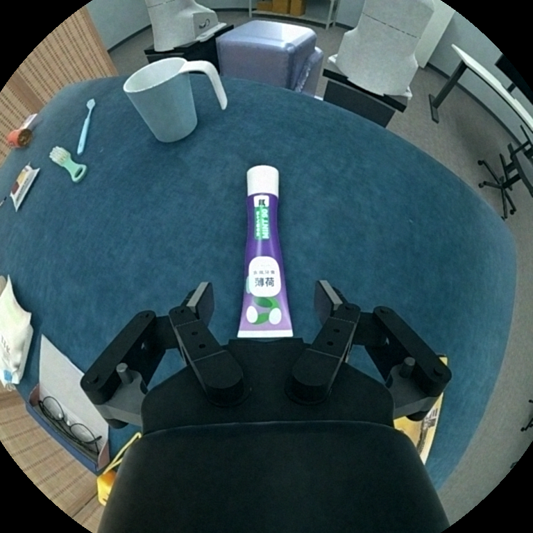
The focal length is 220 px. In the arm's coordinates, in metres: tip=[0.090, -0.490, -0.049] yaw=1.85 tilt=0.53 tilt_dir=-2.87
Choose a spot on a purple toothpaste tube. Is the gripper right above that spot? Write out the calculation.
Purple toothpaste tube: at (261, 271)
Going straight down, the gripper lands at: (263, 297)
Offset right in the picture ≈ -0.002 m
Offset up in the picture ≈ 0.023 m
Picture right, in the arm's axes = (cos(yaw), sin(yaw)) = (cos(1.85), sin(1.85)) = (-0.276, 0.961)
Picture up, in the arm's axes = (-sin(yaw), cos(yaw)) = (-0.961, -0.276)
Move = offset right × picture right + offset up × picture up = -0.002 × (-0.276, 0.961) + 0.023 × (-0.961, -0.276) = (-0.022, -0.008) m
Goal = tip + move = (0.090, -0.490) + (-0.022, -0.008) = (0.068, -0.498) m
Distance to move = √((-0.022)² + (-0.008)²) = 0.023 m
Lined up (within 0.02 m)? 0.023 ≥ 0.02, so no
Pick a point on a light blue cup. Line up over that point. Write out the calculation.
Light blue cup: at (167, 99)
Going straight down, the gripper lands at: (263, 297)
Offset right in the picture ≈ -0.104 m
Offset up in the picture ≈ 0.210 m
Picture right, in the arm's axes = (cos(yaw), sin(yaw)) = (cos(1.85), sin(1.85)) = (-0.276, 0.961)
Picture up, in the arm's axes = (-sin(yaw), cos(yaw)) = (-0.961, -0.276)
Move = offset right × picture right + offset up × picture up = -0.104 × (-0.276, 0.961) + 0.210 × (-0.961, -0.276) = (-0.173, -0.158) m
Goal = tip + move = (0.090, -0.490) + (-0.173, -0.158) = (-0.083, -0.648) m
Distance to move = √((-0.173)² + (-0.158)²) = 0.234 m
Already lined up (within 0.02 m)? 0.234 ≥ 0.02, so no
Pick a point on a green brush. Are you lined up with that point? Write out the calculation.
Green brush: at (62, 154)
Going straight down, the gripper lands at: (263, 297)
Offset right in the picture ≈ -0.358 m
Offset up in the picture ≈ 0.241 m
Picture right, in the arm's axes = (cos(yaw), sin(yaw)) = (cos(1.85), sin(1.85)) = (-0.276, 0.961)
Picture up, in the arm's axes = (-sin(yaw), cos(yaw)) = (-0.961, -0.276)
Move = offset right × picture right + offset up × picture up = -0.358 × (-0.276, 0.961) + 0.241 × (-0.961, -0.276) = (-0.133, -0.411) m
Goal = tip + move = (0.090, -0.490) + (-0.133, -0.411) = (-0.043, -0.901) m
Distance to move = √((-0.133)² + (-0.411)²) = 0.432 m
Lined up (within 0.02 m)? 0.432 ≥ 0.02, so no
